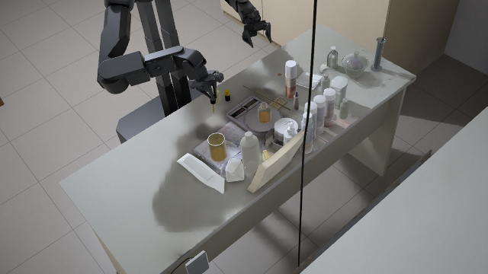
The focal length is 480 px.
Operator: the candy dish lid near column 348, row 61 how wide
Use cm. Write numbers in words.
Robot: Nine centimetres
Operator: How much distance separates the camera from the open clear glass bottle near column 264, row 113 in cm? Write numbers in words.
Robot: One hundred ninety-five centimetres
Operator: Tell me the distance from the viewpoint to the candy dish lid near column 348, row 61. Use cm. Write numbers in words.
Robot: Two hundred fourteen centimetres
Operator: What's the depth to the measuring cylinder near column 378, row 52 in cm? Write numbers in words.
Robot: Two hundred fifteen centimetres
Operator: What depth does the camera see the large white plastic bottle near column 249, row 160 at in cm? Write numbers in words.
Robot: One hundred eighty centimetres
